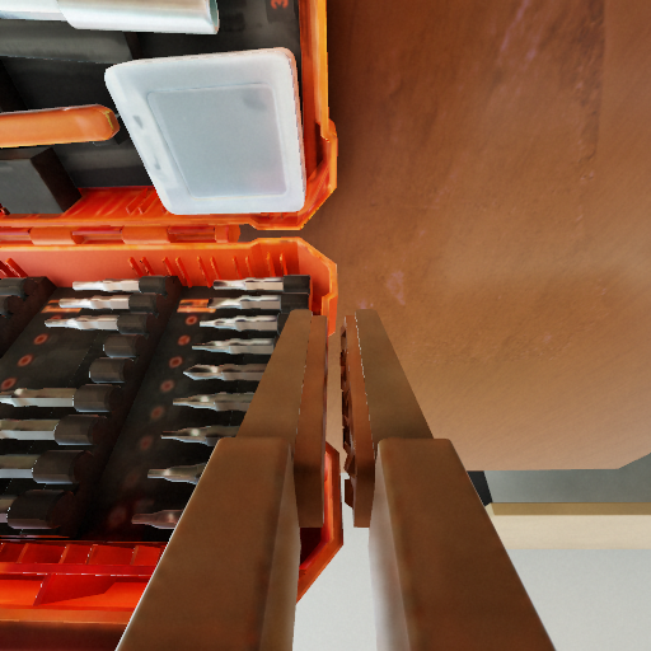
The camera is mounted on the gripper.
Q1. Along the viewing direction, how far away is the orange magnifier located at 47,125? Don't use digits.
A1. Seven centimetres

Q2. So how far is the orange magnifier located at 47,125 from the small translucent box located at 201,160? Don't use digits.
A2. Four centimetres

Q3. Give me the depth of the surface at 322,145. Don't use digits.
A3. Nine centimetres

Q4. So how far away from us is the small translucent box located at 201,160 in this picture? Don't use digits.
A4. Eight centimetres

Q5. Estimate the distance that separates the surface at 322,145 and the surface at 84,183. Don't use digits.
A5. Eight centimetres

